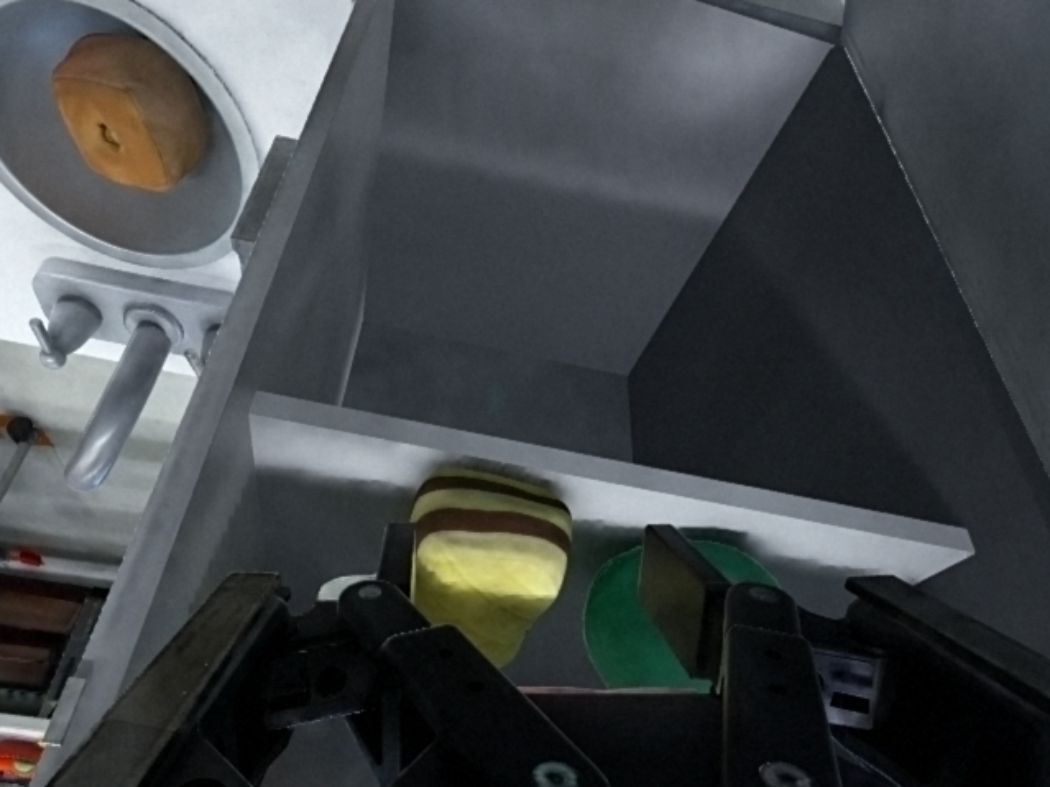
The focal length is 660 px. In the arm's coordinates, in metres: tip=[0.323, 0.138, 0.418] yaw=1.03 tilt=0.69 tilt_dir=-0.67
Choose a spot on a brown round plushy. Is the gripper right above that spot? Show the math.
Brown round plushy: at (114, 105)
Going straight down, the gripper lands at: (544, 2)
Offset right in the image ≈ -0.222 m
Offset up in the image ≈ -0.035 m
Image right, in the arm's axes = (cos(yaw), sin(yaw)) = (cos(1.03), sin(1.03)) = (0.515, 0.857)
Image up, in the arm's axes = (-sin(yaw), cos(yaw)) = (-0.857, 0.515)
Move = offset right · image right + offset up · image up = -0.222 · (0.515, 0.857) + (-0.035) · (-0.857, 0.515) = (-0.084, -0.208) m
Goal = tip + move = (0.323, 0.138) + (-0.084, -0.208) = (0.239, -0.070) m
Length of the move = √((-0.084)² + (-0.208)²) = 0.224 m
Lined up (within 0.02 m)? 0.224 ≥ 0.02, so no
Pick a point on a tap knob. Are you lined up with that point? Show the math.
Tap knob: at (63, 340)
Going straight down, the gripper lands at: (544, 2)
Offset right in the image ≈ -0.285 m
Offset up in the image ≈ -0.164 m
Image right, in the arm's axes = (cos(yaw), sin(yaw)) = (cos(1.03), sin(1.03)) = (0.515, 0.857)
Image up, in the arm's axes = (-sin(yaw), cos(yaw)) = (-0.857, 0.515)
Move = offset right · image right + offset up · image up = -0.285 · (0.515, 0.857) + (-0.164) · (-0.857, 0.515) = (-0.006, -0.329) m
Goal = tip + move = (0.323, 0.138) + (-0.006, -0.329) = (0.317, -0.191) m
Length of the move = √((-0.006)² + (-0.329)²) = 0.329 m
Lined up (within 0.02 m)? 0.329 ≥ 0.02, so no
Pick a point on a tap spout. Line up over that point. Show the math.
Tap spout: at (99, 437)
Going straight down, the gripper lands at: (544, 2)
Offset right in the image ≈ -0.201 m
Offset up in the image ≈ -0.116 m
Image right, in the arm's axes = (cos(yaw), sin(yaw)) = (cos(1.03), sin(1.03)) = (0.515, 0.857)
Image up, in the arm's axes = (-sin(yaw), cos(yaw)) = (-0.857, 0.515)
Move = offset right · image right + offset up · image up = -0.201 · (0.515, 0.857) + (-0.116) · (-0.857, 0.515) = (-0.004, -0.232) m
Goal = tip + move = (0.323, 0.138) + (-0.004, -0.232) = (0.319, -0.094) m
Length of the move = √((-0.004)² + (-0.232)²) = 0.232 m
Lined up already (within 0.02 m)? 0.232 ≥ 0.02, so no
